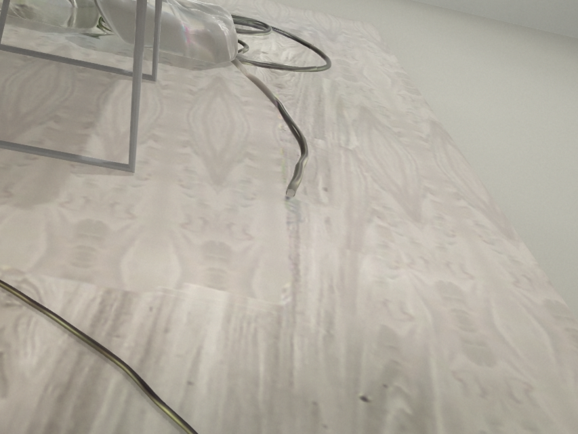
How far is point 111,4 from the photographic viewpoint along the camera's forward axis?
6.060ft

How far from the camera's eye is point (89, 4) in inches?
76.09

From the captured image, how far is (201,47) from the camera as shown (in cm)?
192.1

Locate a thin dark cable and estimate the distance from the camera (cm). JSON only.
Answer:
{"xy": [103, 349], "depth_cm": 89.5}

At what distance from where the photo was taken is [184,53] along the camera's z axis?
196.1cm

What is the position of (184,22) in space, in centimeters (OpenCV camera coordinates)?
(-21.7, -40.4, 187.8)

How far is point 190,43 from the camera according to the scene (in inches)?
75.37

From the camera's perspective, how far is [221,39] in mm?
1919

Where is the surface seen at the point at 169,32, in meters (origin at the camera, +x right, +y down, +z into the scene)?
(-0.251, -0.386, 1.890)

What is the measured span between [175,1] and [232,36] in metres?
0.150

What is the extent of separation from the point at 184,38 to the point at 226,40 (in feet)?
0.307

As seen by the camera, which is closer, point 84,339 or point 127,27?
point 84,339

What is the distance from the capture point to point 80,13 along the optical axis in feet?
6.369

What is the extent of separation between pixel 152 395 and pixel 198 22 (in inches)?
47.14

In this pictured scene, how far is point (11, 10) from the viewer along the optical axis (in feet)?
6.356

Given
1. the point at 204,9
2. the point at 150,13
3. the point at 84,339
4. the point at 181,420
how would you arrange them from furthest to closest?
1. the point at 204,9
2. the point at 150,13
3. the point at 84,339
4. the point at 181,420

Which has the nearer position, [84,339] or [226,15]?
[84,339]

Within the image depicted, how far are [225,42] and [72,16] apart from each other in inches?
13.04
